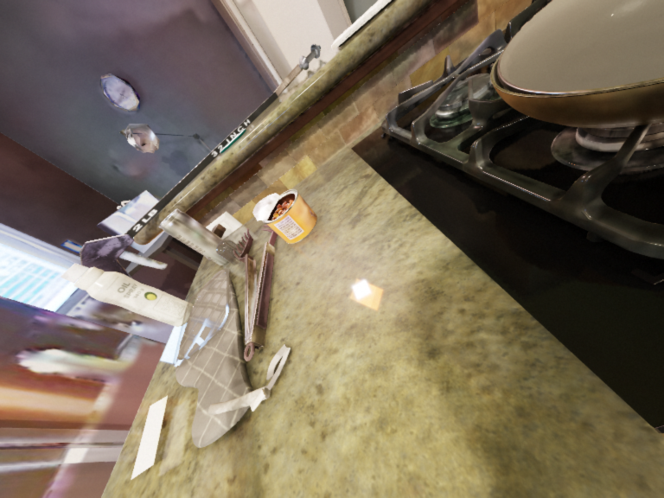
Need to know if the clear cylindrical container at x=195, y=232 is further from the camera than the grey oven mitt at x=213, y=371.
Yes.
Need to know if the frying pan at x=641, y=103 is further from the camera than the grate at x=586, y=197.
No.
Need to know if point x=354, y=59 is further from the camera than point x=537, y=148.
Yes.
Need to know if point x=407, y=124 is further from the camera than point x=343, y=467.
Yes.
